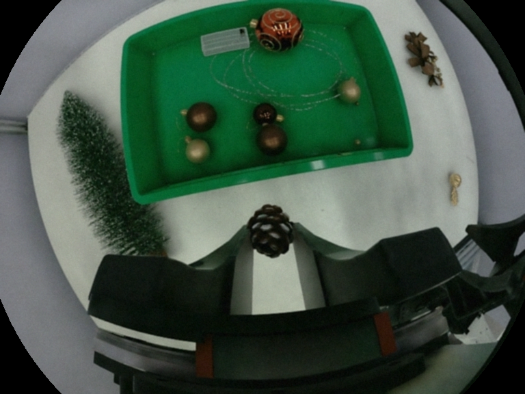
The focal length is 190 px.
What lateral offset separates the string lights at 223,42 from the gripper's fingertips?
Approximately 4.8 centimeters to the left.
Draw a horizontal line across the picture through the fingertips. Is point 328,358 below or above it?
In the picture, point 328,358 is below the fingertips.
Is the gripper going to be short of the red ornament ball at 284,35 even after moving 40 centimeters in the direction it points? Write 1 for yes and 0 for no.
0
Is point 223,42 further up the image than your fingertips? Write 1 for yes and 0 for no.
1.
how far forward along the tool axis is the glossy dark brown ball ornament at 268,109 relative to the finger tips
Roughly 13.4 centimeters.
